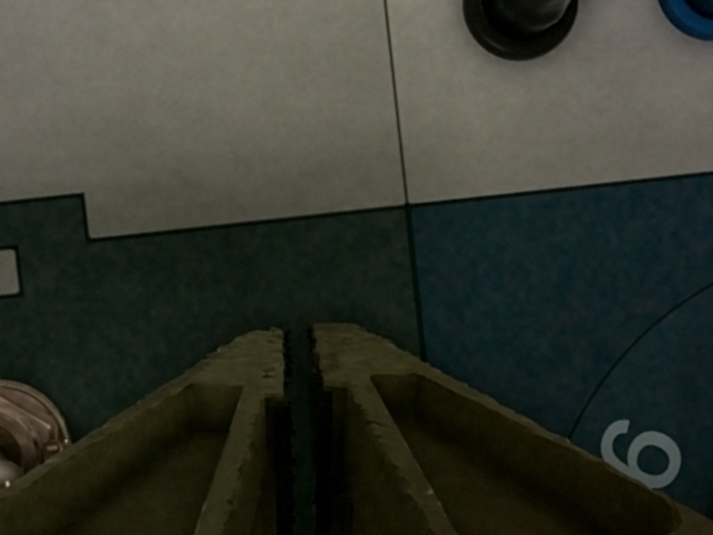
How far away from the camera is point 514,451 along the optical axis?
8.8 centimetres

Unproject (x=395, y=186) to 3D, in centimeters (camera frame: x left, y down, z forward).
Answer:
(-0.5, -0.9, 13.0)

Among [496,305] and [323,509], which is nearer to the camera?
[323,509]

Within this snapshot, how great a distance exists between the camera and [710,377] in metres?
0.13

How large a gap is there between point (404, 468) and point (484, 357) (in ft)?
0.18

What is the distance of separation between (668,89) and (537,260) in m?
0.03

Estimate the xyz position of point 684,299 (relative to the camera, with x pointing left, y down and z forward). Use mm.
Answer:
(-39, 4, 132)

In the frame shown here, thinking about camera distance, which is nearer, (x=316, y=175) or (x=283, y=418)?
(x=283, y=418)

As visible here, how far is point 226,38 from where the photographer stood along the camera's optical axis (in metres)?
0.13

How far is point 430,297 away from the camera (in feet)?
0.43

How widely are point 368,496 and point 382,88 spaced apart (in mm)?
61

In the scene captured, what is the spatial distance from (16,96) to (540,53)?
0.200 feet

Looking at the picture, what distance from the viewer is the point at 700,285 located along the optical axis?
5.22 inches

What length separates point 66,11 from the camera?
5.01 inches

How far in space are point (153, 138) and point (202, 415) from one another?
43 mm

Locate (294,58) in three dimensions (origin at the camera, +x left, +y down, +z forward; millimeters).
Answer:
(7, -24, 129)

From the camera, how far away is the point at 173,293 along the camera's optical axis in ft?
0.42

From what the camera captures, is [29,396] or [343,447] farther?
[29,396]

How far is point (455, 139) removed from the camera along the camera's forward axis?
0.13 metres

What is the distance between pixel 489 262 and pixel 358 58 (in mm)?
28

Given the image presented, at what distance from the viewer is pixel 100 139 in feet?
0.42
